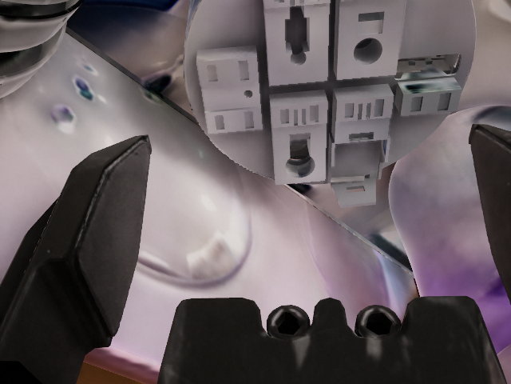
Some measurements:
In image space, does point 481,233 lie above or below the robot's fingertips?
below
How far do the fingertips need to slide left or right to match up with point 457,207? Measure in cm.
6.7 right
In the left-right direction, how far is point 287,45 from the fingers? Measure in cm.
0.4 left
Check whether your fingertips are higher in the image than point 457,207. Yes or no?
yes
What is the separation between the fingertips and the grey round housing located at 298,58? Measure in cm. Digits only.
5.3
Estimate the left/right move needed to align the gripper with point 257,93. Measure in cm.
1.5 left
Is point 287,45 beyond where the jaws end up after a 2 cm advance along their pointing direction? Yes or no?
yes
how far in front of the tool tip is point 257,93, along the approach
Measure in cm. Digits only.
4.6
